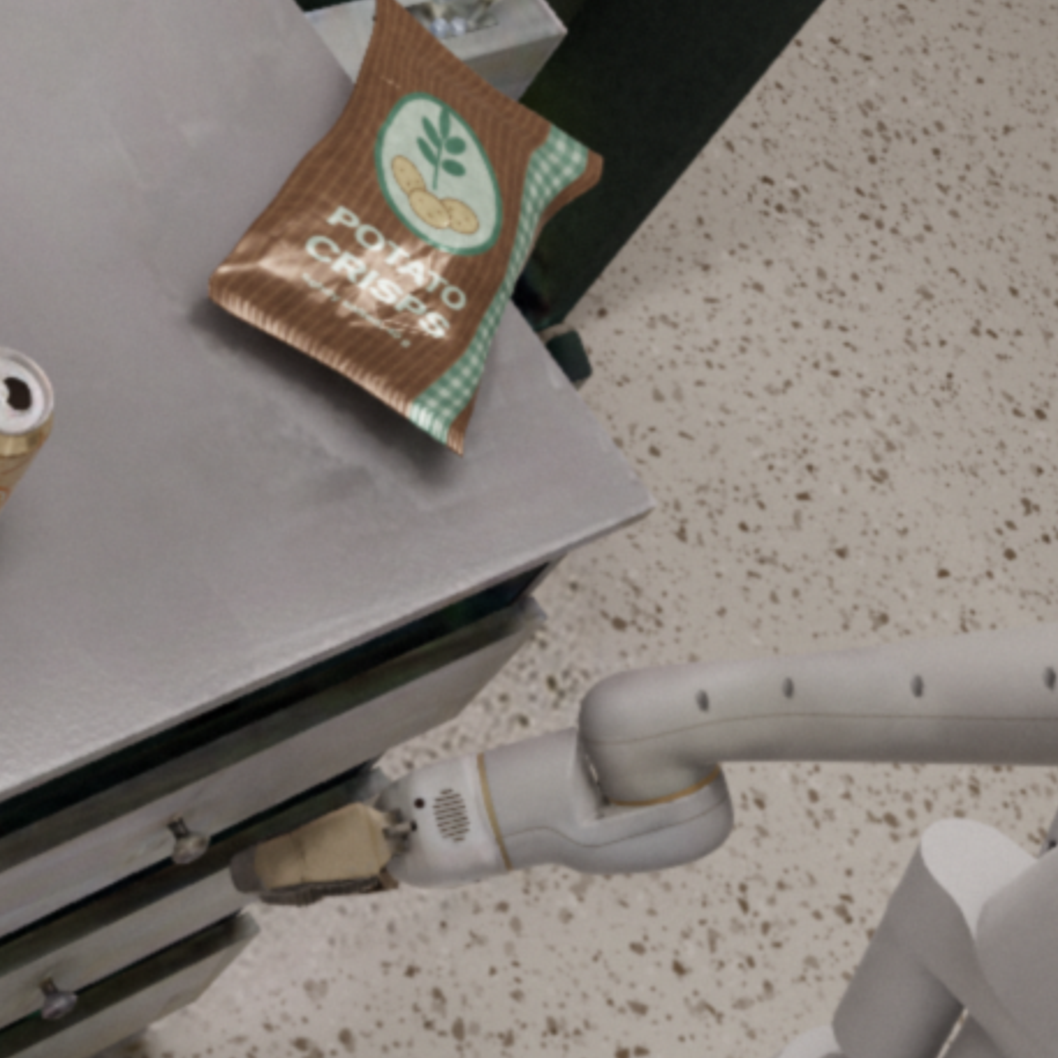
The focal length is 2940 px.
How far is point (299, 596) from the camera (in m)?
1.686
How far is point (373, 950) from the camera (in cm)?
260.2
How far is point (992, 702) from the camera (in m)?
1.760
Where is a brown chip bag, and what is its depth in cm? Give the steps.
Pixel: (424, 274)
Endpoints: (304, 155), (518, 275)
Span in the image = sqrt((518 - 304)^2 + (275 - 155)^2) = 245 px
Actual span: about 15.4 cm
Depth = focal length * actual span / span in the image = 2940 * 15.4 / 245 = 184.8 cm
